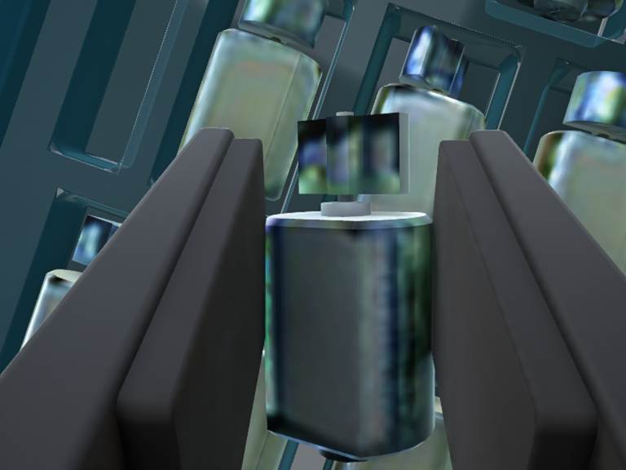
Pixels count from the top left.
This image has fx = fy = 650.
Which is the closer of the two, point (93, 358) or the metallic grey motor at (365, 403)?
point (93, 358)
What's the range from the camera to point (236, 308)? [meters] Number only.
0.054
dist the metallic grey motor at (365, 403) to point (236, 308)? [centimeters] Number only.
2.1
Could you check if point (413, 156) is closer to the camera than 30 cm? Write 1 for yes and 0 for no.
1
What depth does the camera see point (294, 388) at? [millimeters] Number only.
72
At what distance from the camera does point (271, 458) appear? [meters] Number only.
0.110
